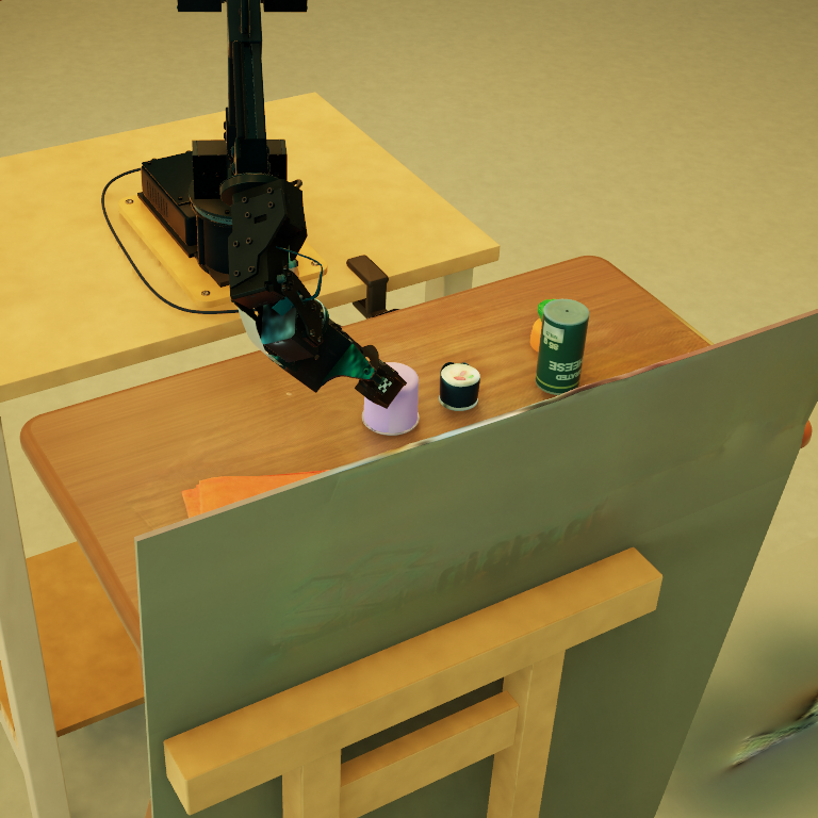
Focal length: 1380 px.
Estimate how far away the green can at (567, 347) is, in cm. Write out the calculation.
Actual size ≈ 4.0 cm
Edges: (538, 344), (584, 349)
Size in the image = √((584 - 538)² + (349 - 344)²) = 46 px
Distance = focal length · actual size / size in the image = 1380 · 4.0 / 46 = 120.0 cm
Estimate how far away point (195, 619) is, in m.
0.90
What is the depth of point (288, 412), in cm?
119.1
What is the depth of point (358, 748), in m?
1.12
